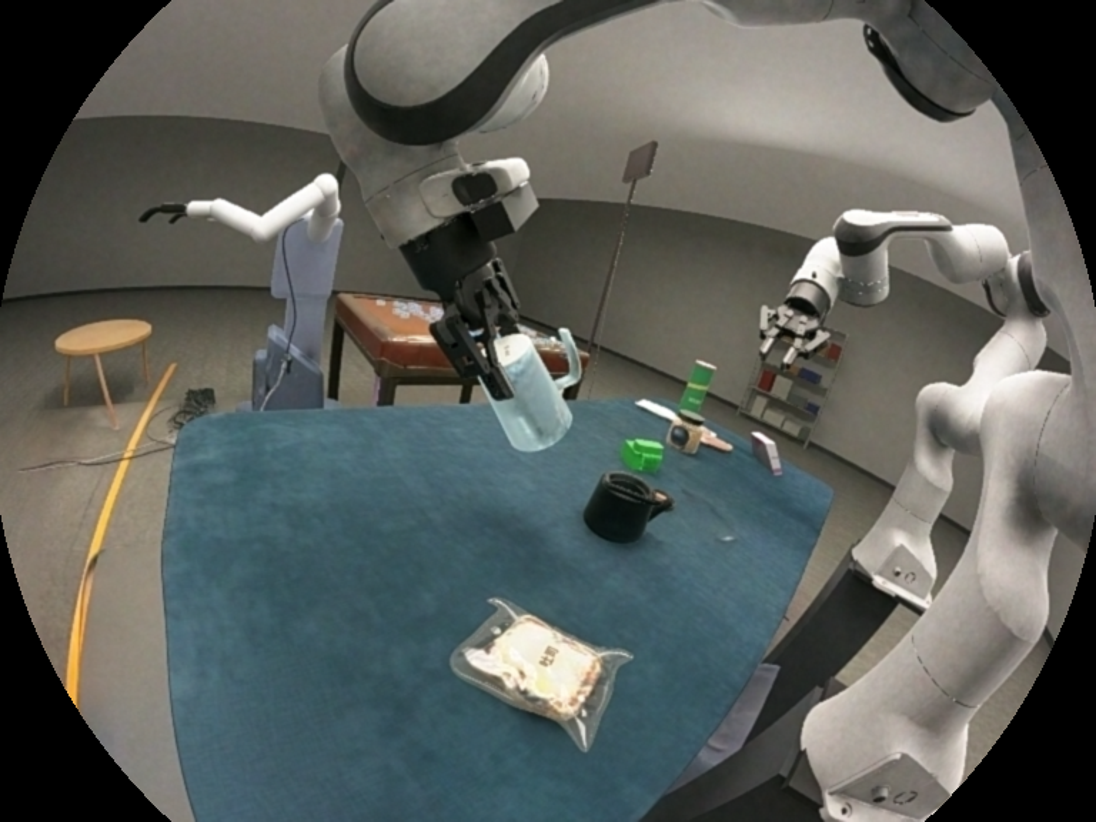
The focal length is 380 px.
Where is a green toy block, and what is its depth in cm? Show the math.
Position in the image: (640, 450)
Opposite edges: (621, 452), (662, 457)
Apparent size = sqrt((662 - 621)**2 + (457 - 452)**2) = 41 px
Real size ~ 8.2 cm
Distance = focal length * real size / apparent size = 380 * 8.2 / 41 = 76.0 cm
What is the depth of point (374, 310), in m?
1.564
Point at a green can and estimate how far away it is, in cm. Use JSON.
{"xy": [702, 378], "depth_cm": 112.9}
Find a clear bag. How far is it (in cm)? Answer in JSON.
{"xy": [531, 657], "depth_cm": 26.5}
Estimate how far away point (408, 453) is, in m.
0.558
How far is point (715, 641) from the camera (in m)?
0.339
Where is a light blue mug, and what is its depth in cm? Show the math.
Position in the image: (521, 417)
Opposite edges: (513, 334), (563, 435)
Apparent size = sqrt((563 - 513)**2 + (435 - 334)**2) = 113 px
Real size ~ 11.8 cm
Distance = focal length * real size / apparent size = 380 * 11.8 / 113 = 39.7 cm
